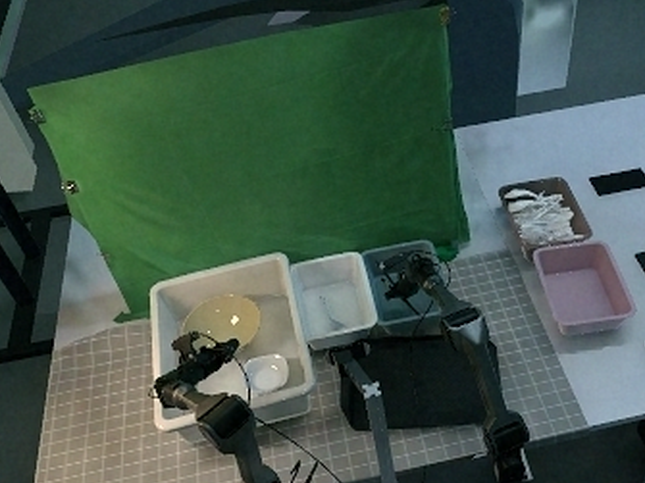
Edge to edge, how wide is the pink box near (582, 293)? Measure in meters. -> 0.24
